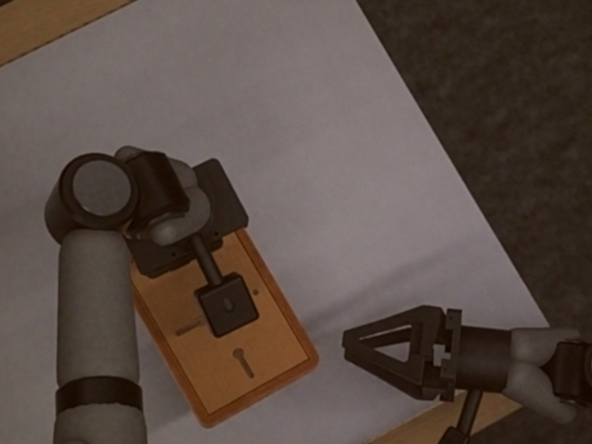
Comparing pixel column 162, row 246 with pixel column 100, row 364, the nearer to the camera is pixel column 100, row 364.
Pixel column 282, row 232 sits 196 cm from the camera.
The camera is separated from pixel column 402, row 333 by 181 cm.
